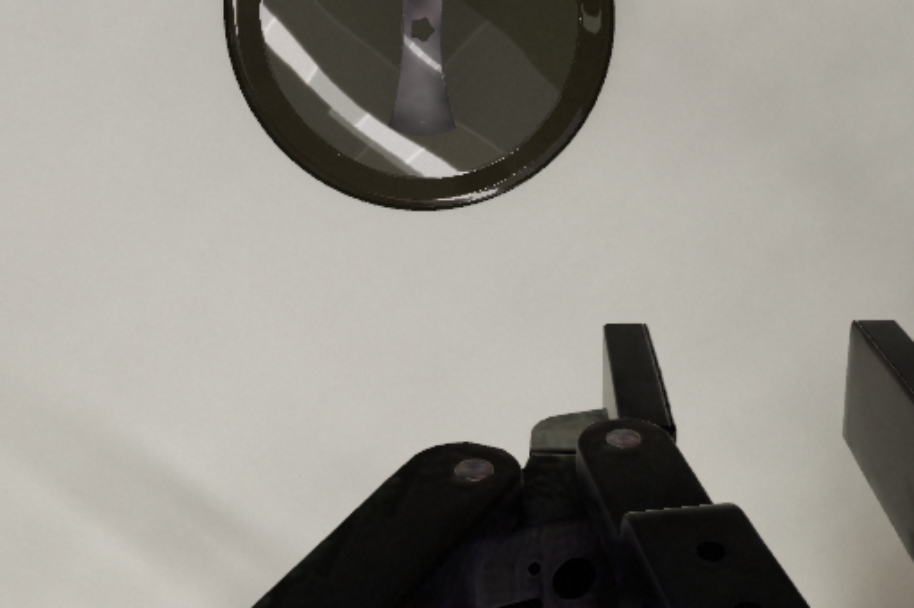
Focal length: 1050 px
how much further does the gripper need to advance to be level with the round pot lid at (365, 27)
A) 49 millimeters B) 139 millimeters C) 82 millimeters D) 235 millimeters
B)
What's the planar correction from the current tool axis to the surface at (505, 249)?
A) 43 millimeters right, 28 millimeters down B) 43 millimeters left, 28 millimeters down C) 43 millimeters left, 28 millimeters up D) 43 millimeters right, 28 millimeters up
B)
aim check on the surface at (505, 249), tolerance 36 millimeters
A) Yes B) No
B)
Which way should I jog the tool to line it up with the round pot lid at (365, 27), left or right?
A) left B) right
A)
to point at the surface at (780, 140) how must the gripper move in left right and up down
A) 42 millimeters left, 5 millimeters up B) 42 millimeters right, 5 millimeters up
B)
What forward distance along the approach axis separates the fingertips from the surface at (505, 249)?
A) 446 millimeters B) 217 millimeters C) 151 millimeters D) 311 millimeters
C)
